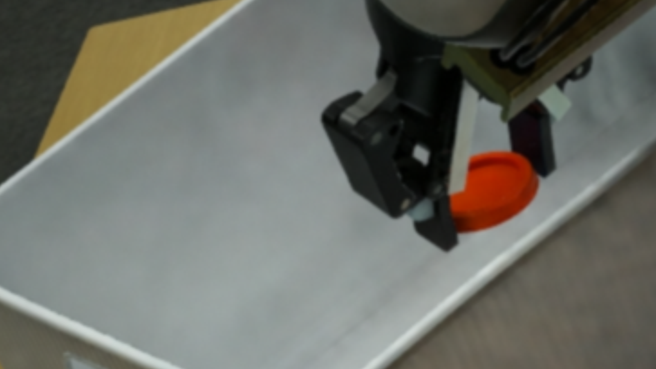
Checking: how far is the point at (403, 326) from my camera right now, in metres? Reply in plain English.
Estimated at 2.05 metres.

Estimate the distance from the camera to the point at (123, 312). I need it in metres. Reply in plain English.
Maybe 2.00 metres.

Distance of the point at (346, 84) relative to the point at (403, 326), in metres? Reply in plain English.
My estimate is 0.11 metres.

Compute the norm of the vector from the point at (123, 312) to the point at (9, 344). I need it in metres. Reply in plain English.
That's roughly 0.09 metres.

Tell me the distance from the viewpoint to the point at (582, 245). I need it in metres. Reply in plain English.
Maybe 1.79 metres.

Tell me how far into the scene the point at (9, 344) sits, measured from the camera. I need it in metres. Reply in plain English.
Roughly 1.92 metres from the viewpoint.

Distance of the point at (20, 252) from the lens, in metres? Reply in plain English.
Estimated at 1.96 metres.

